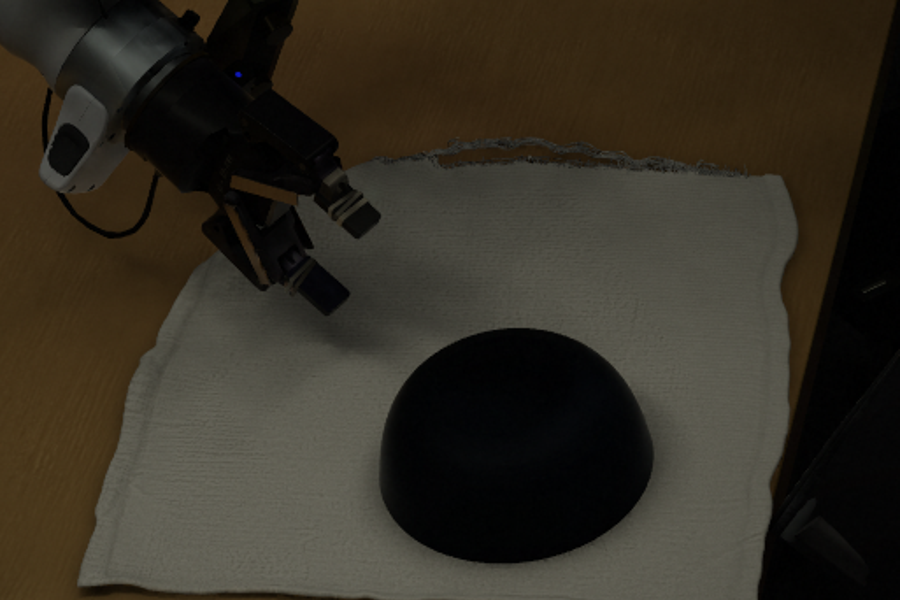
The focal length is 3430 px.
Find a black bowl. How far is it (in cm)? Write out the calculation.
Position in the image: (486, 437)
Edges: (380, 445), (652, 445)
Size in the image = 652 - 380 = 272 px
Real size ≈ 16.6 cm
Depth = focal length * real size / size in the image = 3430 * 16.6 / 272 = 209.3 cm
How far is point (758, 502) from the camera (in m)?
2.076
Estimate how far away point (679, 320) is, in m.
2.211
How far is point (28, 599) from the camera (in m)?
2.116
